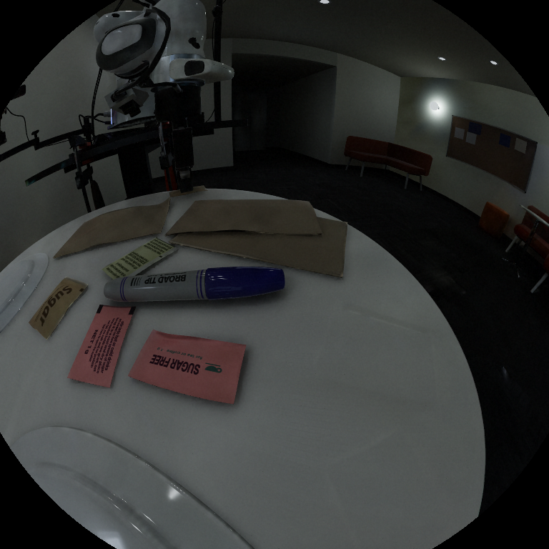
the brown napkin located at (149, 214) observed depth ... 10.1 inches.
3D dist the brown napkin located at (149, 214) to the overlapping brown napkins located at (228, 218) ... 4.8 inches.
the green sweetener packet located at (141, 259) camera range ... 6.9 inches.
the pink sweetener packet located at (182, 366)–the surface at (136, 337) distance ... 1.7 inches.
the pink sweetener packet located at (182, 366) distance to camera ... 3.9 inches.
